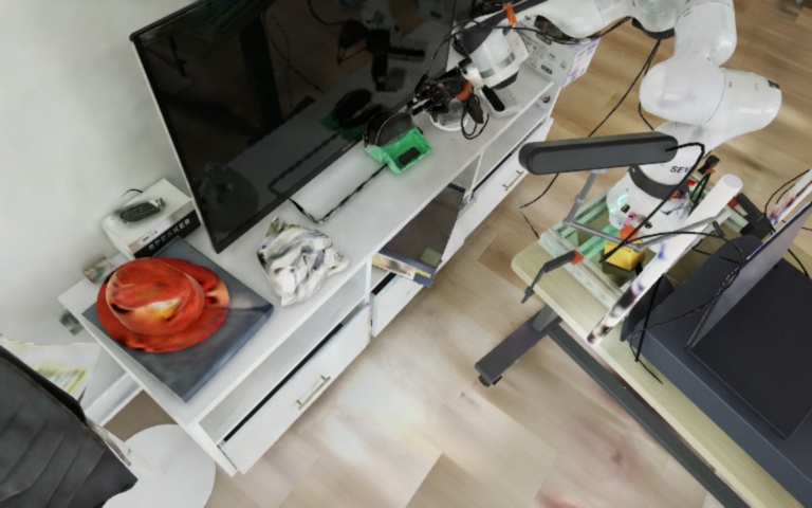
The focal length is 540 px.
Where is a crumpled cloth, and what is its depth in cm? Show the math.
Pixel: (302, 252)
Edges: (269, 226), (319, 287)
Span in pixels = sqrt((319 - 269)**2 + (287 - 226)**2) = 79 px
Actual span ~ 18.9 cm
Distance from the camera = focal length * actual span / span in pixels = 540 * 18.9 / 79 = 129.2 cm
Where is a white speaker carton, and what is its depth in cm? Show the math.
Pixel: (169, 217)
Edges: (116, 247), (189, 197)
Span in pixels = sqrt((189 - 116)**2 + (247 - 197)**2) = 88 px
Actual span ~ 20.8 cm
Distance from the camera = focal length * actual span / span in pixels = 540 * 20.8 / 88 = 127.6 cm
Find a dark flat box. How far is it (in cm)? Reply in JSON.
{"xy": [215, 354], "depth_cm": 116.7}
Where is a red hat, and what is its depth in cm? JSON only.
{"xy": [184, 318], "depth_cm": 116.1}
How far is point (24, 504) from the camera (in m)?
0.82
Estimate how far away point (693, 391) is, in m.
1.09
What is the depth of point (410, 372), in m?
1.86
